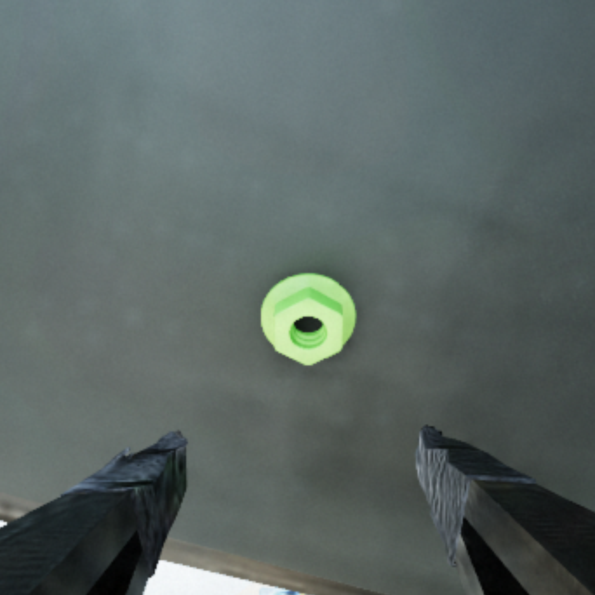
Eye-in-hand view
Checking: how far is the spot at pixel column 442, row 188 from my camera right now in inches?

Depth: 6.1 inches.

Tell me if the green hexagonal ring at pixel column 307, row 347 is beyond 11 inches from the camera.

no

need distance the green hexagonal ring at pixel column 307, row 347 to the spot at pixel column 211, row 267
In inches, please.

Looks like 1.8 inches.

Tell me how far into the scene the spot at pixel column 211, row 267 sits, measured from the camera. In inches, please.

The camera is 6.6 inches from the spot at pixel column 211, row 267.

